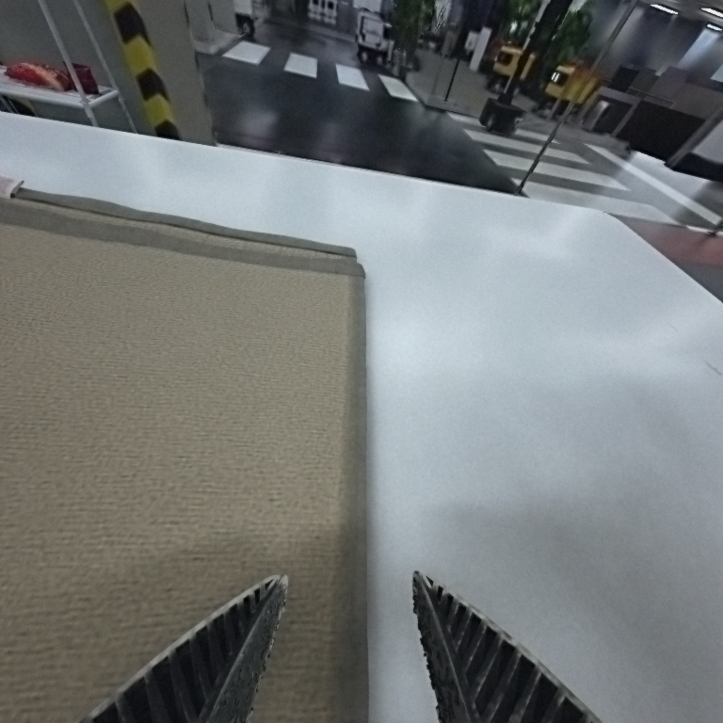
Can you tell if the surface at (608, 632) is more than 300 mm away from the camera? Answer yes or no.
No
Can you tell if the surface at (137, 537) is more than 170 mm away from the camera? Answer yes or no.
No
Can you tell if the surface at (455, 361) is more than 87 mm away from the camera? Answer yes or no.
Yes
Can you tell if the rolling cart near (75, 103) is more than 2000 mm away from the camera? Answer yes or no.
No
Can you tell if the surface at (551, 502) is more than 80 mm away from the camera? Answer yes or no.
Yes
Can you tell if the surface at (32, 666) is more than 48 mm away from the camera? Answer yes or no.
Yes
